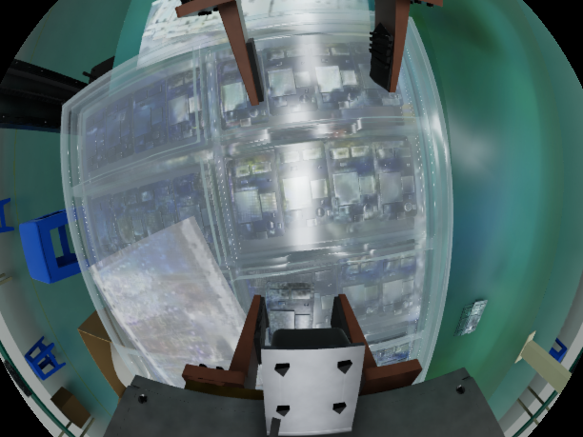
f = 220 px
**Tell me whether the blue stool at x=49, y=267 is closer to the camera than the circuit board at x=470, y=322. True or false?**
false

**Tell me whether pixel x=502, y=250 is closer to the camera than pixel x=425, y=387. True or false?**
false

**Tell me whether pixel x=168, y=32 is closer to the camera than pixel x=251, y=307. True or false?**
false

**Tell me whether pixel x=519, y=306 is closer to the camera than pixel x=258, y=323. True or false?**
false

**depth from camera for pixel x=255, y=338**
roughly 10.0 centimetres

